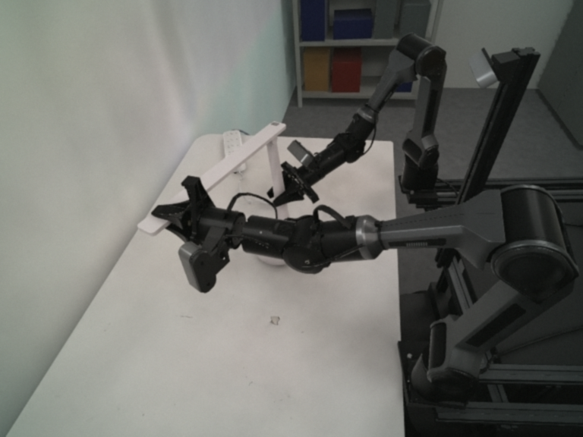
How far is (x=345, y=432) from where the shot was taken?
2.012 ft

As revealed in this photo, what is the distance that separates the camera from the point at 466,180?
2.300 ft

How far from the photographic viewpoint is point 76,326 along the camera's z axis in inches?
31.49

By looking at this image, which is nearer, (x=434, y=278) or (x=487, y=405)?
(x=487, y=405)

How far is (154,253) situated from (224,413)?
0.471 metres

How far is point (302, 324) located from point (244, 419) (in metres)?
0.219

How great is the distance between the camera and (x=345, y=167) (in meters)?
1.157

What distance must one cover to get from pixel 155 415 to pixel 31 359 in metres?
0.302

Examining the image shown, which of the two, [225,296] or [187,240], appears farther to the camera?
[225,296]

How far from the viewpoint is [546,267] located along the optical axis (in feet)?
1.032

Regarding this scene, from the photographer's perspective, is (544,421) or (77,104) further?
(77,104)

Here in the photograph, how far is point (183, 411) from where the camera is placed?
656 mm

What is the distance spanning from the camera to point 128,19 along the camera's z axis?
92.8 cm

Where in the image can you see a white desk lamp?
(267, 136)

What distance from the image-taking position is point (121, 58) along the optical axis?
2.987 ft

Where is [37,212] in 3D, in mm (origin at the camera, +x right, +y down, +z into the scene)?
(-520, -12, 704)

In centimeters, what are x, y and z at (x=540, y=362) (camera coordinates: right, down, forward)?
(50.5, 29.2, 69.8)

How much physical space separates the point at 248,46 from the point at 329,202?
4.267 feet
